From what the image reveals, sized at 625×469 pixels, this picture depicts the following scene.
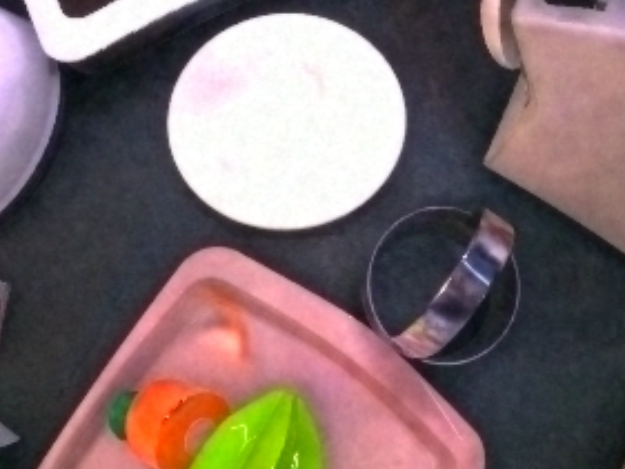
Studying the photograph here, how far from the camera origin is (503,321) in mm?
192

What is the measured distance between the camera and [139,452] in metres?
0.182

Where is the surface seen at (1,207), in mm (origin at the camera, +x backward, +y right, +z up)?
(-217, -137, 17)

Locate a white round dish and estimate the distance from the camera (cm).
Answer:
[305, 92], 23.4 cm

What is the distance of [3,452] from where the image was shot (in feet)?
0.648

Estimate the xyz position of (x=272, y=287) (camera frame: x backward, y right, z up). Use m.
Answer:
(-0.210, -0.015, -0.021)

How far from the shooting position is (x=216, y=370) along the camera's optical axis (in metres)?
0.215

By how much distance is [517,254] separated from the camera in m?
0.223

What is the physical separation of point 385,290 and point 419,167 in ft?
0.178

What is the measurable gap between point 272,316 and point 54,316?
9.9 cm

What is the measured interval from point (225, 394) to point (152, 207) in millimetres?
86

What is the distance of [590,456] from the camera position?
20.7cm

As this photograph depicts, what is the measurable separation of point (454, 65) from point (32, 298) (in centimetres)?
22.0

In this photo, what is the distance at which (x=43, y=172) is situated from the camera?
0.228 m

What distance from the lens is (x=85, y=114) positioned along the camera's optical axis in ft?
0.786
